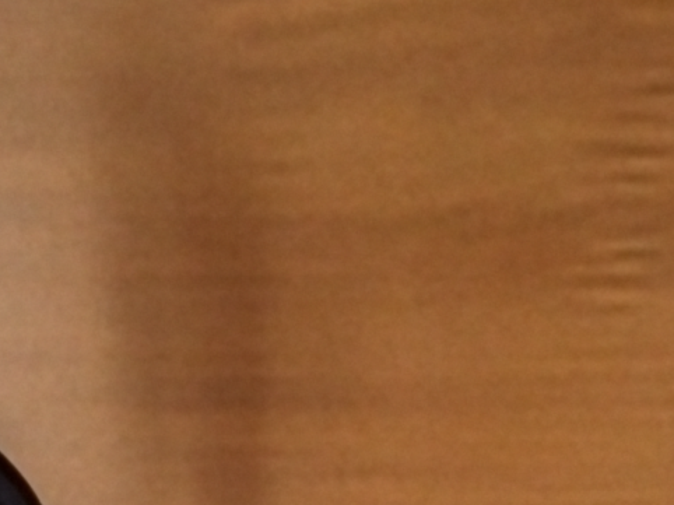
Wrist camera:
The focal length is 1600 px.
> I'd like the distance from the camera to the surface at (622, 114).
about 16.3 cm
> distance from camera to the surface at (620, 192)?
about 16.7 cm
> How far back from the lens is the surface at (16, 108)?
about 16.0 cm
